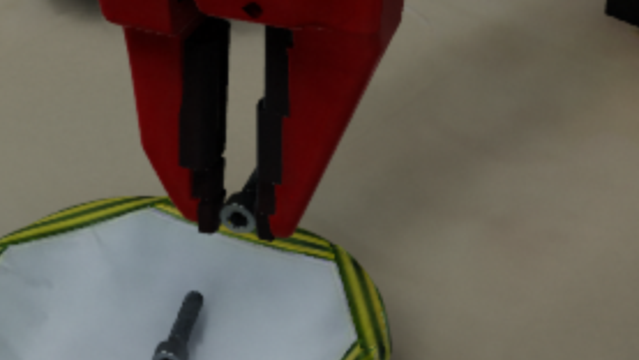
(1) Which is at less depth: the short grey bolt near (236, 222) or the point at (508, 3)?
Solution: The short grey bolt near (236, 222)
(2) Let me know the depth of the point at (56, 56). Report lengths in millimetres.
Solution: 524 mm
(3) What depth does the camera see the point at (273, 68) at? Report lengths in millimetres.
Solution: 277 mm
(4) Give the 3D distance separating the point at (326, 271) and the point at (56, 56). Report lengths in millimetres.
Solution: 220 mm
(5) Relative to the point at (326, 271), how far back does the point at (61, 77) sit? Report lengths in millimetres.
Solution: 153 mm
